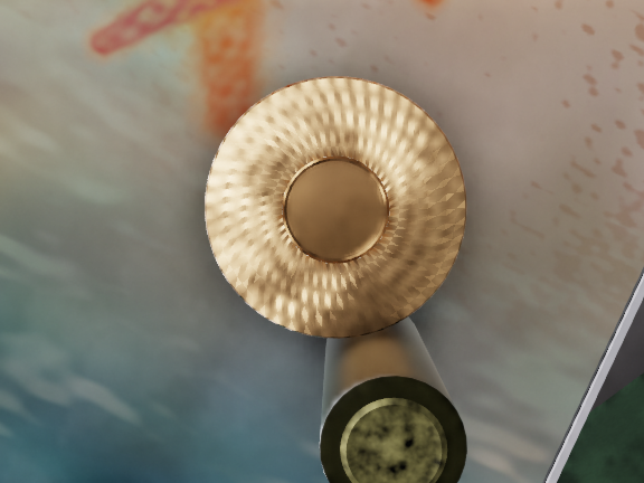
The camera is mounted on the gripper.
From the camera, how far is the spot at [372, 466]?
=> 130 mm.
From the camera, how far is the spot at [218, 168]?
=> 159 mm.
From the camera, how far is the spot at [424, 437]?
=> 129 mm.
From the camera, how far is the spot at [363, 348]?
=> 152 mm.
